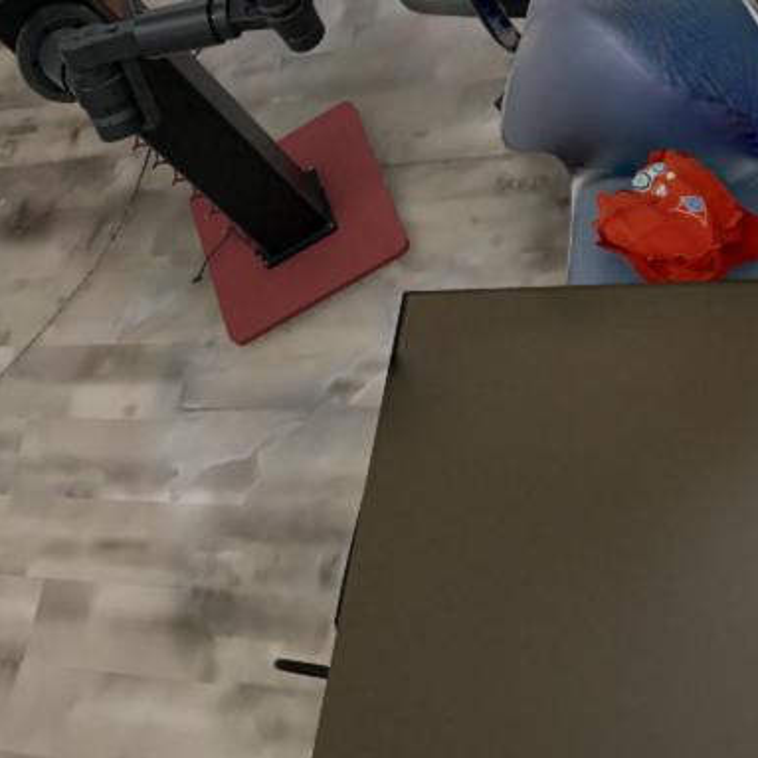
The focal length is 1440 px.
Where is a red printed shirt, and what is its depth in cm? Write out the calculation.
Location: (673, 230)
Edges: (636, 273), (719, 180)
Apparent size = √((719 − 636)² + (273 − 180)²) = 125 px
Physical size ≈ 20.9 cm
Depth = focal length × physical size ÷ apparent size = 1440 × 20.9 ÷ 125 = 240.8 cm
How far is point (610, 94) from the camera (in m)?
2.364
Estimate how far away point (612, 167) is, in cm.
249.1
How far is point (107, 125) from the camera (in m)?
2.283
